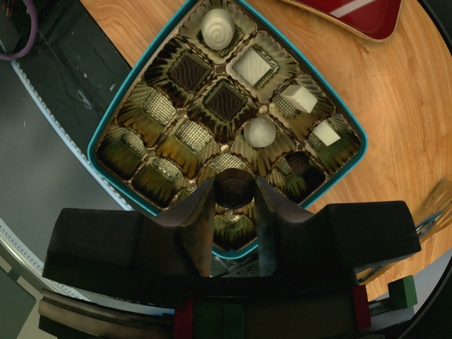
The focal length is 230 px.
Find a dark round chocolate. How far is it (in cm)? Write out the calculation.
Position in the image: (240, 195)
Edges: (233, 167), (235, 209)
Size in the image = sqrt((235 - 233)**2 + (209 - 167)**2) = 42 px
True size ~ 2.7 cm
Depth = focal length * true size / size in the image = 230 * 2.7 / 42 = 14.8 cm
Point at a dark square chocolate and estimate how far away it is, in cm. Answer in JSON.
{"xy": [221, 101], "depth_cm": 18.8}
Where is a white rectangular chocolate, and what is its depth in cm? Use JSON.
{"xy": [291, 95], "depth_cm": 16.8}
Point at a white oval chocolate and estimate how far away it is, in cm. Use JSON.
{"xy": [217, 19], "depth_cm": 14.0}
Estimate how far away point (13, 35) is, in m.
0.154
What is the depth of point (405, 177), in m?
0.240
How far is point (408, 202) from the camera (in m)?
0.258
